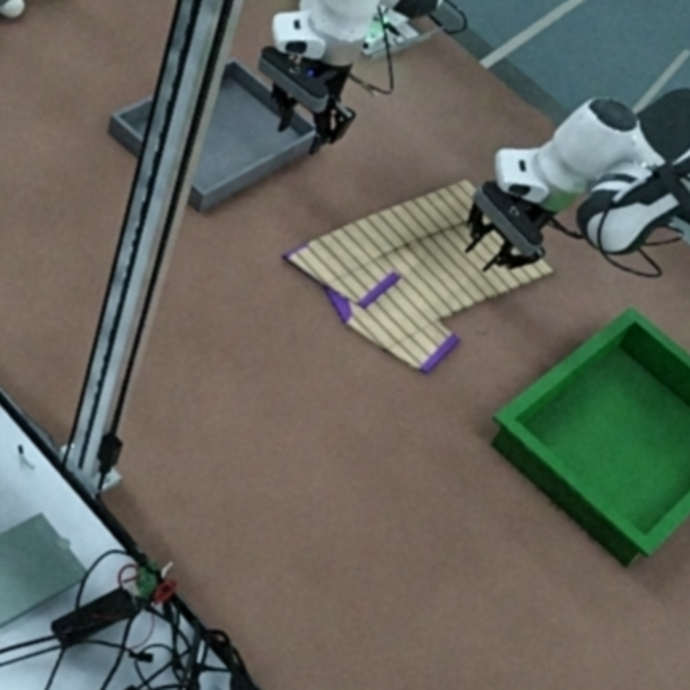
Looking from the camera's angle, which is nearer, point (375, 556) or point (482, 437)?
point (375, 556)

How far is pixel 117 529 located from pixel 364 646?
0.347 meters

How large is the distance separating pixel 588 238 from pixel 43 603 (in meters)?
0.858

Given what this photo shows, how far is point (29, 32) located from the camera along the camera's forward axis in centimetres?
236.9

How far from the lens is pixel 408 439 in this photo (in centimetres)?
203.9

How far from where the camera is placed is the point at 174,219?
1500 mm

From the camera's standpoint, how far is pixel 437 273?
2.268 meters

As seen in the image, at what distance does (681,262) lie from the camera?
8.090ft

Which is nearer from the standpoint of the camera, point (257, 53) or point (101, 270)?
point (101, 270)

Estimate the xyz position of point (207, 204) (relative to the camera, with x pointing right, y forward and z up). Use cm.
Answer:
(-21.3, 221.4, 21.8)

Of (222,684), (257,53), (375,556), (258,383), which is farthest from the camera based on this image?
(257,53)

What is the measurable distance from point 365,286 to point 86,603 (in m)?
0.702

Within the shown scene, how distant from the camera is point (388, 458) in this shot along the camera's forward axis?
2007mm

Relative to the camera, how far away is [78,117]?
7.455ft

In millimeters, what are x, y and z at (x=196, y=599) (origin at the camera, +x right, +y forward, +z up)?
(-184, 1778, -317)

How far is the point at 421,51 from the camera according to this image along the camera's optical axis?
8.677ft

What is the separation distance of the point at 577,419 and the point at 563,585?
29.9 cm
